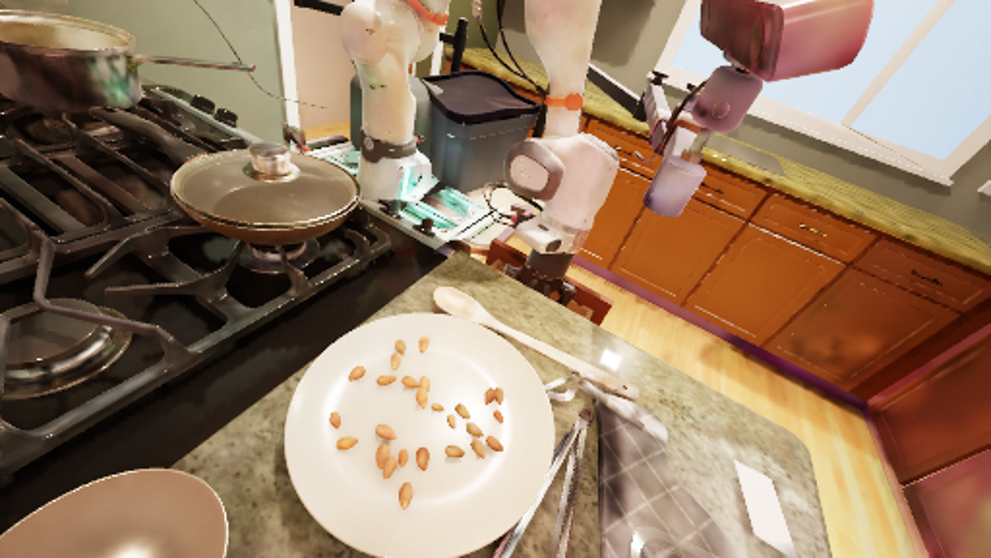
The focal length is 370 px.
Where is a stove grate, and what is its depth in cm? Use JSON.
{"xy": [66, 227], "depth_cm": 41.9}
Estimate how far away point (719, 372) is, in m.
1.94
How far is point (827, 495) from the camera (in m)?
1.53
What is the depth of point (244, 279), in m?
0.46
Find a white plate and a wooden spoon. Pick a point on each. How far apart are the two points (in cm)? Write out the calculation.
White plate: pixel (355, 500), depth ≈ 30.1 cm
Wooden spoon: pixel (459, 309), depth ≈ 51.1 cm
Offset in the image plane ≈ 15.4 cm
Depth offset = 51.1 - 30.1 = 21.0 cm
Distance = √(offset in the image plane² + depth offset²) = √(15.4² + 21.0²) = 26.0 cm
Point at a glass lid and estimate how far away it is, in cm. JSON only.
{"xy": [312, 185], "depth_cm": 45.0}
